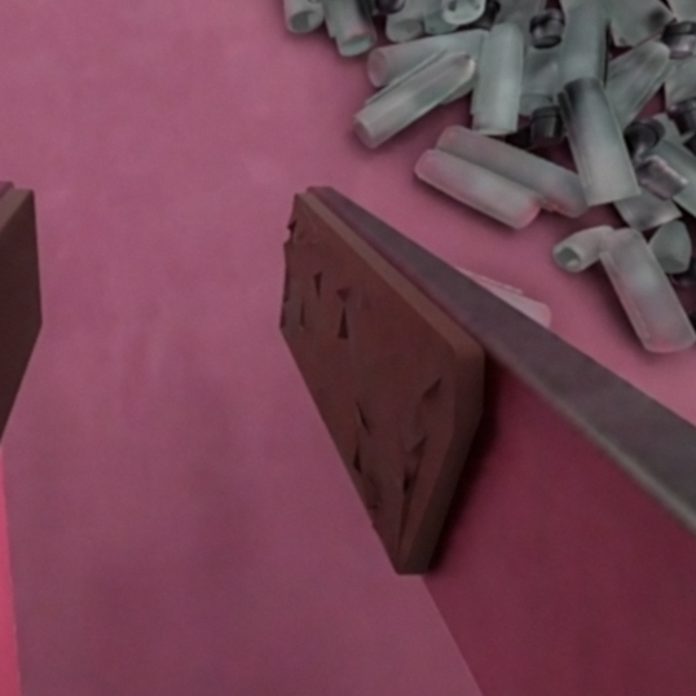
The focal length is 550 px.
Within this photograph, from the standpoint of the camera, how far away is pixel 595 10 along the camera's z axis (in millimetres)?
174

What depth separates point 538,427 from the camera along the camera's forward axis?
3.8 centimetres

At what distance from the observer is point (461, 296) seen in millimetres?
48

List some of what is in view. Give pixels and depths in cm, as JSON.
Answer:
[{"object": "loose pen cap", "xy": [498, 117], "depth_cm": 16.8}]

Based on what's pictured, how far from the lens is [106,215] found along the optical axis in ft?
0.441

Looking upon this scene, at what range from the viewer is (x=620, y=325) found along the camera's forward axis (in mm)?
188

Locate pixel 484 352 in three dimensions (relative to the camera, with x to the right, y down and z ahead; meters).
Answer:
(0.007, -0.001, 0.042)

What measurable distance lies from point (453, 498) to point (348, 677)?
0.124m

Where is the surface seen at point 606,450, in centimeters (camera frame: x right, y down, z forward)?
(1.1, 0.4, 3.4)

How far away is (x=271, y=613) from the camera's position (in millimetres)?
146

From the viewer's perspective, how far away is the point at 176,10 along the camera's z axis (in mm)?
145

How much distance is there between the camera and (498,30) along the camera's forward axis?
16.4 cm

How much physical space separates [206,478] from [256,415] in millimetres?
20
